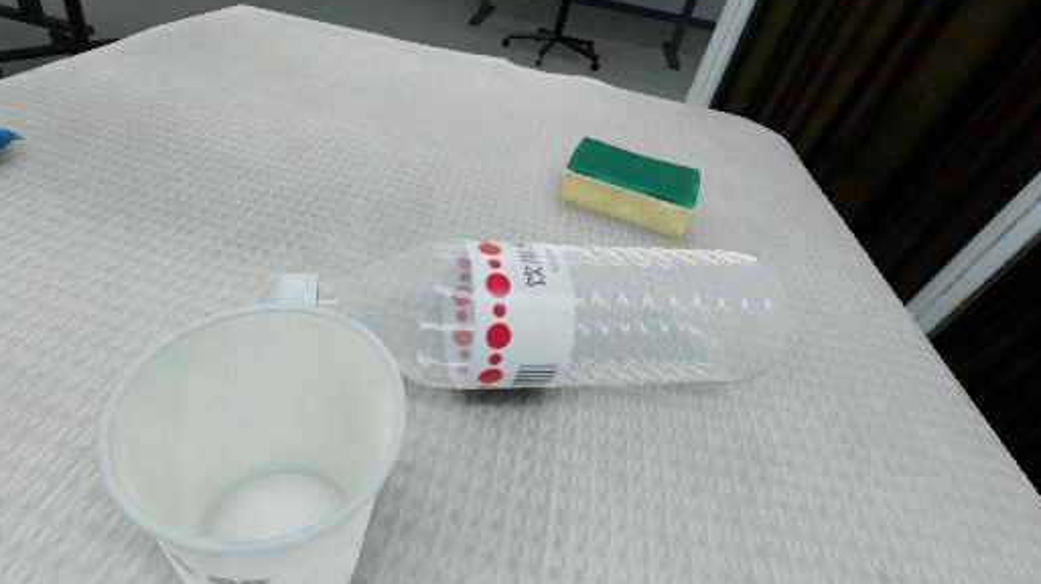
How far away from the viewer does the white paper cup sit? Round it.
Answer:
11 cm.
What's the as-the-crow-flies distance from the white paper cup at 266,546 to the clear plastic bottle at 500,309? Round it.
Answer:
12 cm.
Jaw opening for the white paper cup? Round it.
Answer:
7 cm.
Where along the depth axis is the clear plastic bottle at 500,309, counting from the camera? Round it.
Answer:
21 cm.
